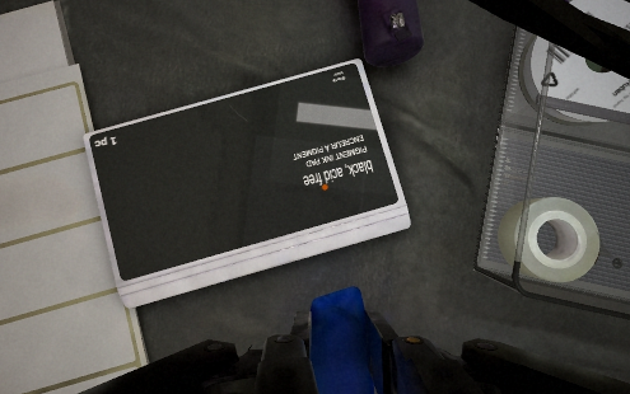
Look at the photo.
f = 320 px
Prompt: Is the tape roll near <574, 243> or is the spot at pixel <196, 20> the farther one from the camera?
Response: The spot at pixel <196, 20> is further away.

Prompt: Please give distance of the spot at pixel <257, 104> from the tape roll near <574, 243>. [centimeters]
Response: I get 22.5 centimeters.

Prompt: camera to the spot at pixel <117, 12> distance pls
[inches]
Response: About 9.3 inches.

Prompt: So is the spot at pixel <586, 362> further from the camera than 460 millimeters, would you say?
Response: no

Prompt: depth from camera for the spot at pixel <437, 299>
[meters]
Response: It's 0.220 meters away.

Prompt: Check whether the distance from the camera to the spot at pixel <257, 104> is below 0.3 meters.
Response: yes

